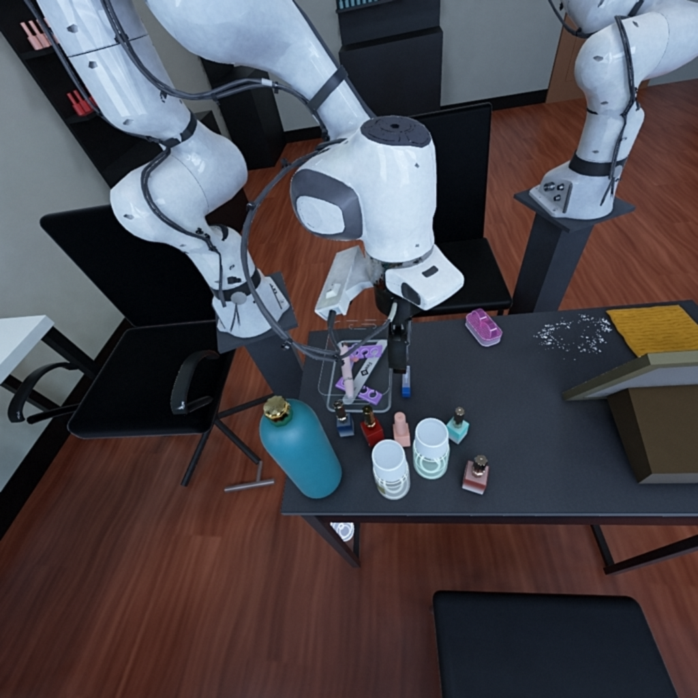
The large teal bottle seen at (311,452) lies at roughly 43.0 cm from the camera.
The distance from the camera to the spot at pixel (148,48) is 46.0 cm.
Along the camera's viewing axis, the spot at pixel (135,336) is 126.4 cm out.
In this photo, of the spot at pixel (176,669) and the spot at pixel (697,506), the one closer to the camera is the spot at pixel (697,506).
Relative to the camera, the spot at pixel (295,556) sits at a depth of 115.7 cm.
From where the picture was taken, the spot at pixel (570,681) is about 56.8 cm away.
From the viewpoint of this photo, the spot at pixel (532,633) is 61.4 cm away.
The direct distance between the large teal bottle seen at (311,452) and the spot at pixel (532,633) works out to 57.5 cm.
